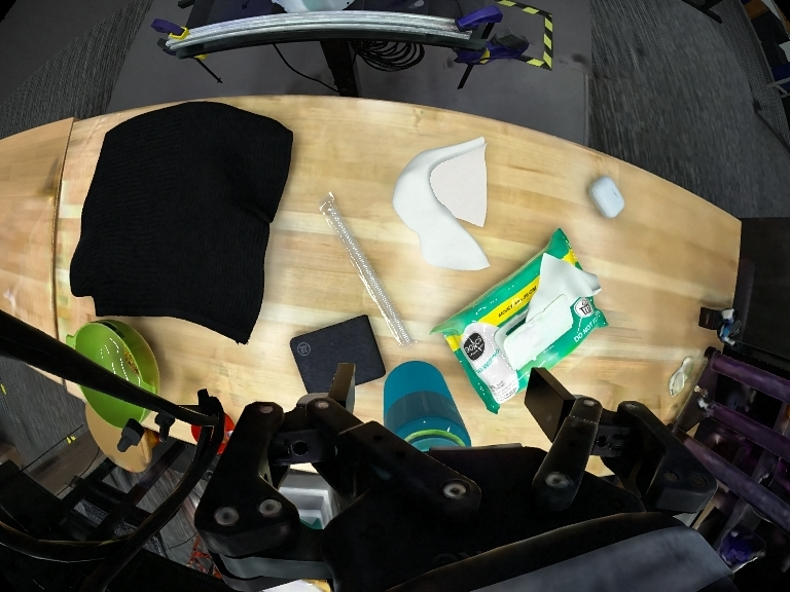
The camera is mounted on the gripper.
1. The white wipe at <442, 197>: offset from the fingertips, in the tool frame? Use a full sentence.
The gripper should go 48 millimeters to the right, 118 millimeters up and 300 millimeters forward.
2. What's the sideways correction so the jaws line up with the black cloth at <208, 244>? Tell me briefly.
274 millimeters to the left, more or less.
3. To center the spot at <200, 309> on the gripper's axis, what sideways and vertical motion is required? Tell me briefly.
You'd move 287 millimeters to the left and 25 millimeters down.
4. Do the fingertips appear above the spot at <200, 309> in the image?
No.
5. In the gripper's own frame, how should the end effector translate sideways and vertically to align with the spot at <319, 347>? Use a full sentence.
It's 124 millimeters to the left and 87 millimeters down in the gripper's frame.
